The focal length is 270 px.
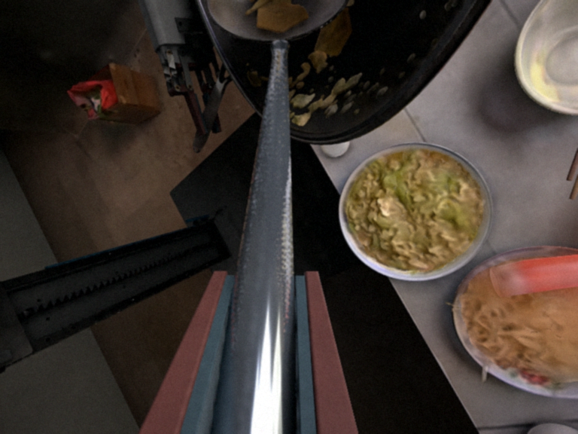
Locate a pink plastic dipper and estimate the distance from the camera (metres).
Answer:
(539, 270), 0.252 metres

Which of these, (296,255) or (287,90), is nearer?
(287,90)

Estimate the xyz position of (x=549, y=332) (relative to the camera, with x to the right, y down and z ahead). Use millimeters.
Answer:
(295, 131, 309)

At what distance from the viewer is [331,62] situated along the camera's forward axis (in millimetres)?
292

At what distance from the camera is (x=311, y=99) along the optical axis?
287 millimetres

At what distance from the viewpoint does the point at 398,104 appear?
0.523 feet

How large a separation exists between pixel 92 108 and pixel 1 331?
1373 mm

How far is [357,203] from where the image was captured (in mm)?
393

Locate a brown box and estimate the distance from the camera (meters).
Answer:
(132, 107), 1.408 meters

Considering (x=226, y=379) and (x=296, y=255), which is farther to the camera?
(x=296, y=255)

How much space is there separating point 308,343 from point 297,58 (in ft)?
1.08

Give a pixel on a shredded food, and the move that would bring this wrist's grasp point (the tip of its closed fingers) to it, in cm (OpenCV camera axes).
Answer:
(523, 318), offset (27.9, 9.0, 22.6)

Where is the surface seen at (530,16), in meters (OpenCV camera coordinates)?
(0.228, -0.190, 0.258)

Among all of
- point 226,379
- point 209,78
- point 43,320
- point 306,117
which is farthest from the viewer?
point 43,320

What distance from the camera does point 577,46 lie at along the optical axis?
28.8cm

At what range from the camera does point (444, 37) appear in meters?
0.12

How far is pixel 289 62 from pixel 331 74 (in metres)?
0.06

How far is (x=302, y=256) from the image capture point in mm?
865

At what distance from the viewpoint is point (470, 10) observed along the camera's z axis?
0.371ft

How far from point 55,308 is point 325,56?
66.6cm
